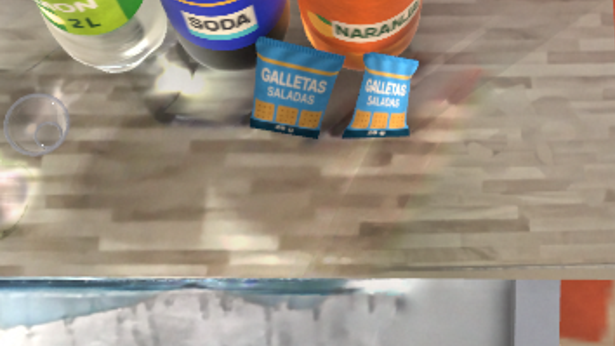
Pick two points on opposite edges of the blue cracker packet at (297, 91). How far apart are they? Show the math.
Physical size ≈ 6.2 cm
Edges: (255, 82), (329, 99)
Size in pixels = √((329 − 255)² + (99 − 82)²) = 76 px
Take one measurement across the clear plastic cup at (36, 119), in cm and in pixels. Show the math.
Physical size ≈ 5.2 cm
Edges: (36, 93), (36, 156)
Size in pixels = 156 − 93 = 63 px
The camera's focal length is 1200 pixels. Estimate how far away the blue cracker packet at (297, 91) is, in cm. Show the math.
Depth = focal length × physical size / size in pixels = 1200 × 6.2 / 76 = 97.9 cm
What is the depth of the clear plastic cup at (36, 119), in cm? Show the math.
Depth = focal length × physical size / size in pixels = 1200 × 5.2 / 63 = 99.0 cm
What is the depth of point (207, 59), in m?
0.991
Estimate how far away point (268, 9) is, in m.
0.923
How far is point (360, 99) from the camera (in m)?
1.009
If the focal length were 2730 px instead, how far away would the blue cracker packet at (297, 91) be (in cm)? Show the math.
Depth = focal length × physical size / size in pixels = 2730 × 6.2 / 76 = 222.7 cm
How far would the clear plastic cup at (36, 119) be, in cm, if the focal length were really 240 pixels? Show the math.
Depth = focal length × physical size / size in pixels = 240 × 5.2 / 63 = 19.8 cm
